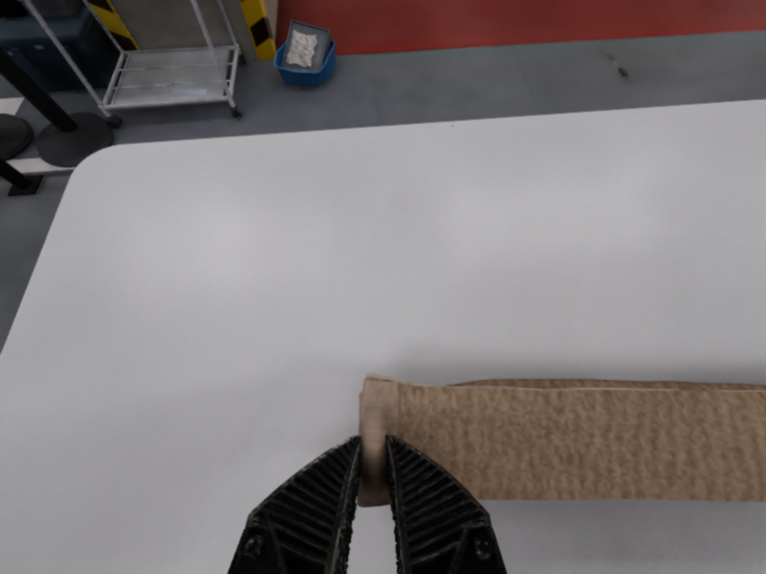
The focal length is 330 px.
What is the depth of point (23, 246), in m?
1.198
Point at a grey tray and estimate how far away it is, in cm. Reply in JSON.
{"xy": [322, 47], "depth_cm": 156.3}
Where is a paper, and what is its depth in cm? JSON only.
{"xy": [307, 44], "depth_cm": 154.1}
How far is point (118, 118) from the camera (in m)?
1.444
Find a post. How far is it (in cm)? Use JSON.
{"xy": [62, 146], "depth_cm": 136.7}
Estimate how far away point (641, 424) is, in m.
0.160
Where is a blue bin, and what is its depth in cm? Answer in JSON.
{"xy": [305, 76], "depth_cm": 152.1}
